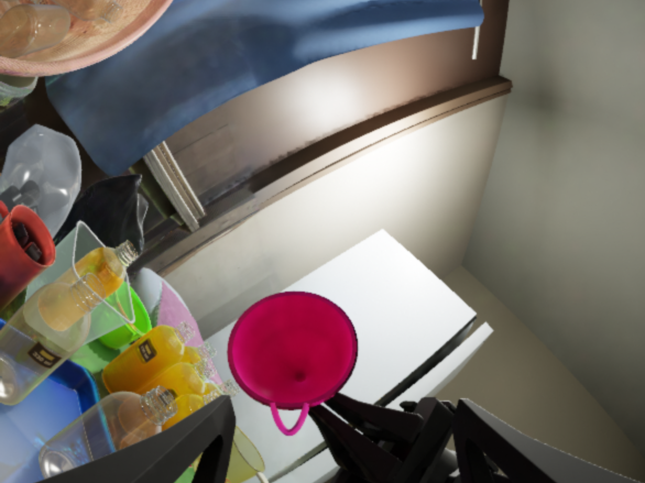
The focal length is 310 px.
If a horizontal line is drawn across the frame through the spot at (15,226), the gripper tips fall below it.
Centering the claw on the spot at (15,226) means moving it 33 centimeters left and 7 centimeters up.
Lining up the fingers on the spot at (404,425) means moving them 4 centimeters right and 7 centimeters down.
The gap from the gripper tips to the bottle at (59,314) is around 22 centimeters.
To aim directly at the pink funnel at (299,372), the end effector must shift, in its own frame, down.
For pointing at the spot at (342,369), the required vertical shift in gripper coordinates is down.
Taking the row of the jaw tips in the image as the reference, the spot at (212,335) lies above it.
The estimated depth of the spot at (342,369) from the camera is 16 centimeters.
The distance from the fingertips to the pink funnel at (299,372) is 9 centimeters.
